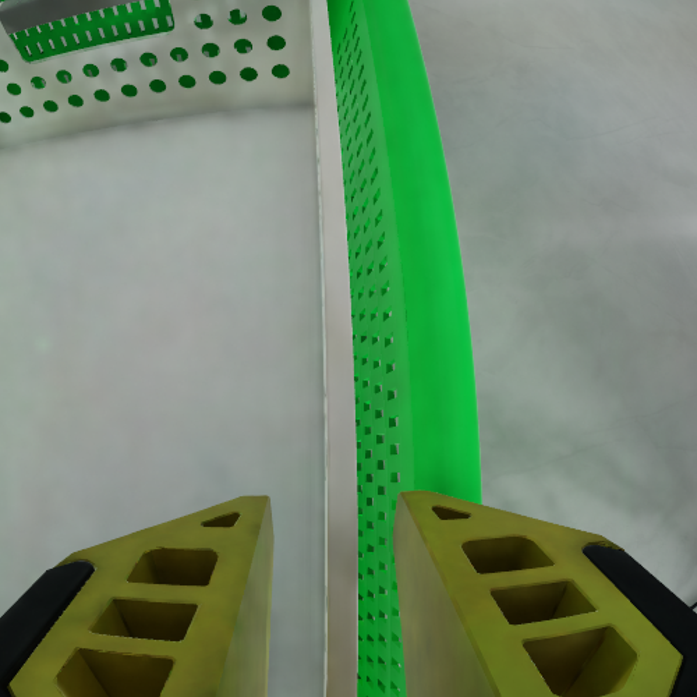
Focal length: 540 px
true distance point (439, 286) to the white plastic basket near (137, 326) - 12.5 centimetres
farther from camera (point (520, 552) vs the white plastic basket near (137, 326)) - the white plastic basket near (137, 326)
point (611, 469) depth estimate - 21.7 centimetres
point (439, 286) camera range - 12.6 centimetres
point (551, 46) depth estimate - 27.2 centimetres
